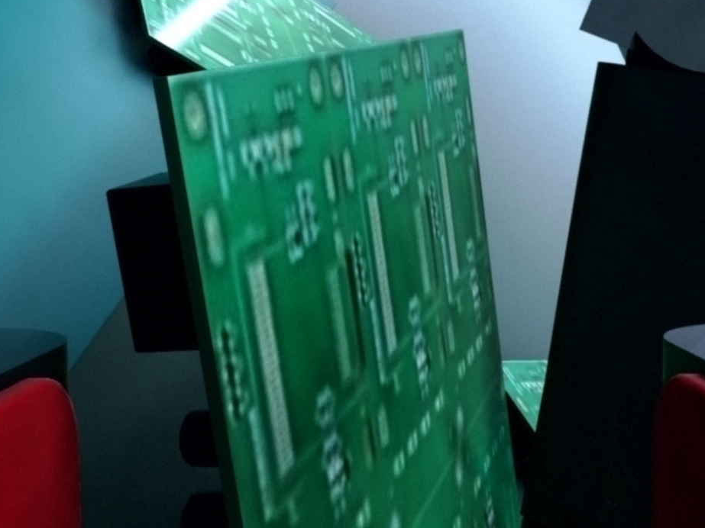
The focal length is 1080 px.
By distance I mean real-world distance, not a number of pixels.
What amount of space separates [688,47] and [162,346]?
0.382 ft

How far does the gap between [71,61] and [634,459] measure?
18.8 centimetres

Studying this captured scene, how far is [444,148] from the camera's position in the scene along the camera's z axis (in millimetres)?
199

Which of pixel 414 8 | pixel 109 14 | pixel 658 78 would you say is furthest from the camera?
pixel 414 8

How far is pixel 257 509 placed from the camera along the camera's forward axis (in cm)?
11.4

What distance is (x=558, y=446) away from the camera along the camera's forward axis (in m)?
0.205

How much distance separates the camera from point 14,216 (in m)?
0.233

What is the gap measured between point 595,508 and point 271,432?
0.342ft

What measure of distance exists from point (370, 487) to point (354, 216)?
37mm

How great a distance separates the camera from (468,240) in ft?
0.695

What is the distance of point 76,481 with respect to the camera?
117 millimetres

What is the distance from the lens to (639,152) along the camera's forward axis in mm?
193

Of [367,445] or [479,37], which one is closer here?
[367,445]

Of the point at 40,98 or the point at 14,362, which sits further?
the point at 40,98

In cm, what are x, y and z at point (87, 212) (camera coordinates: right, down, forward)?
(-6.2, -1.2, 25.3)

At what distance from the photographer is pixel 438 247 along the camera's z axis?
190mm

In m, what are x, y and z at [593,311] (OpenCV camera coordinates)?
(0.045, 0.009, 0.200)
